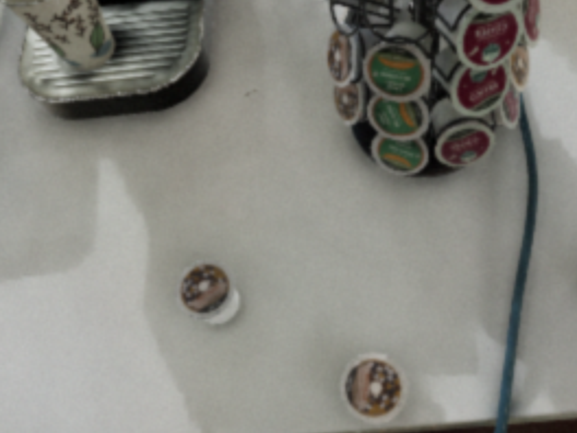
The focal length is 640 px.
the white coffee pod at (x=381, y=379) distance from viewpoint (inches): 19.5
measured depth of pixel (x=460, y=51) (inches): 16.3
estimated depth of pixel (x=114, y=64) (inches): 26.4
